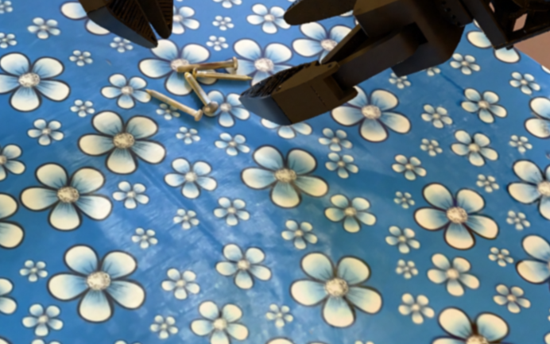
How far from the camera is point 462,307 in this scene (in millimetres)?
759

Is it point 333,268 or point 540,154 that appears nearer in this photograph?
point 333,268

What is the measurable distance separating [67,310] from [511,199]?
34.0 centimetres

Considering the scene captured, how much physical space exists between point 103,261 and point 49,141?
114 mm

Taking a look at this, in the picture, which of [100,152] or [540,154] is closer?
[100,152]

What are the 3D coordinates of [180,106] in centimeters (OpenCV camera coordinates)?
(-7.1, -5.0, 83.6)

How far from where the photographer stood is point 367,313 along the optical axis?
745 millimetres

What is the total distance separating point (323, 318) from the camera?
73.7 centimetres

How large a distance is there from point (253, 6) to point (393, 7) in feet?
0.873

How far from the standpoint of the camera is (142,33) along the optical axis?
0.812 metres

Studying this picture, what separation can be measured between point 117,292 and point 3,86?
20.5cm

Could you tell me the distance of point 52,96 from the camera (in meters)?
0.833

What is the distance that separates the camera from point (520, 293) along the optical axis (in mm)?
773

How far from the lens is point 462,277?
775 millimetres

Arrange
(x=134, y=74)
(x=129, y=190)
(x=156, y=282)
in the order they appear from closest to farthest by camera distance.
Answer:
(x=156, y=282), (x=129, y=190), (x=134, y=74)

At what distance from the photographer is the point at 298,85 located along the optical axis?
0.708 metres

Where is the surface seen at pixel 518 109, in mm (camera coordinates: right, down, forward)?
(198, -51, 894)
